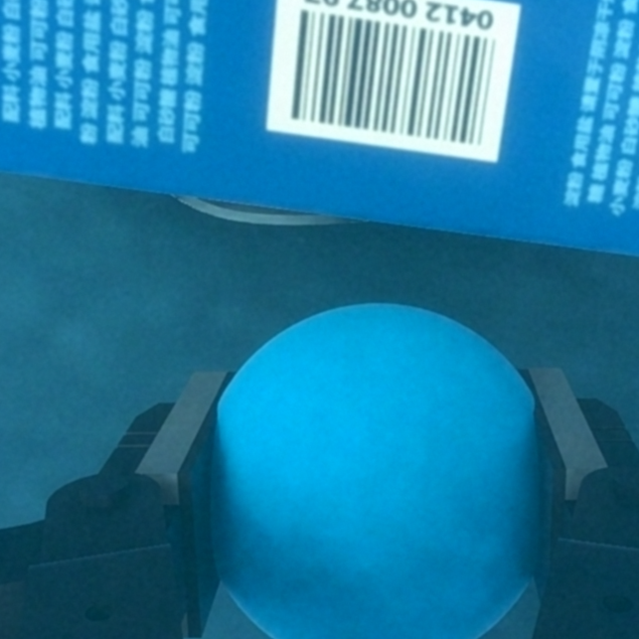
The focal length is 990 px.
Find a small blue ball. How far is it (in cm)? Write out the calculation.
Position in the image: (325, 466)
Endpoints: (211, 471), (538, 471)
Apparent size = 538 − 211 = 327 px
True size ≈ 4.1 cm
Depth = focal length × true size / apparent size = 990 × 4.1 / 327 = 12.4 cm
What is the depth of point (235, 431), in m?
0.126
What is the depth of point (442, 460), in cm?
11.9
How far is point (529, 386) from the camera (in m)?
0.142
